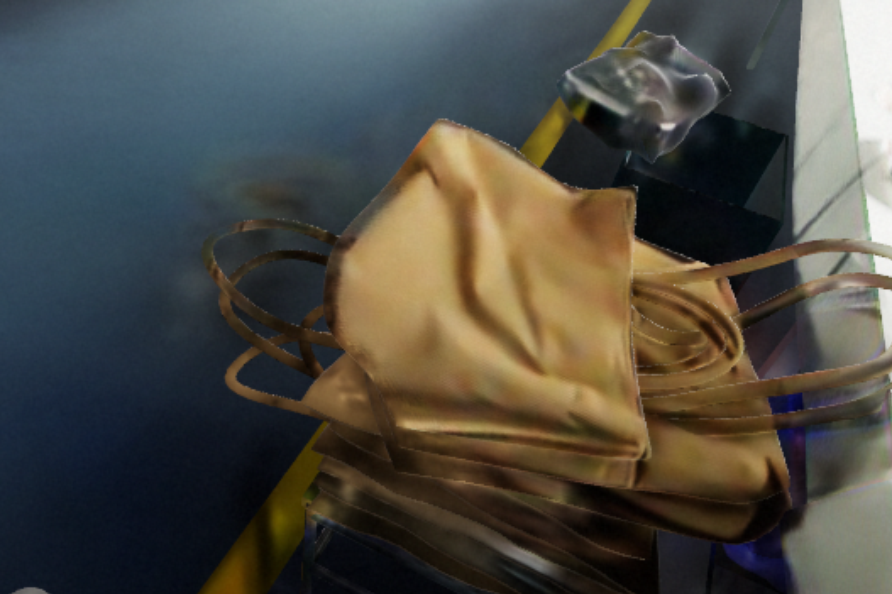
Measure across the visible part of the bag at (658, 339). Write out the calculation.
Actual size: about 55.3 cm
Opposite edges: (333, 247), (883, 403)
Apparent size = sqrt((883 - 333)^2 + (403 - 247)^2) = 572 px
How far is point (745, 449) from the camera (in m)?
0.623
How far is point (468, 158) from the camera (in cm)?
84.7
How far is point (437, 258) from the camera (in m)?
0.745
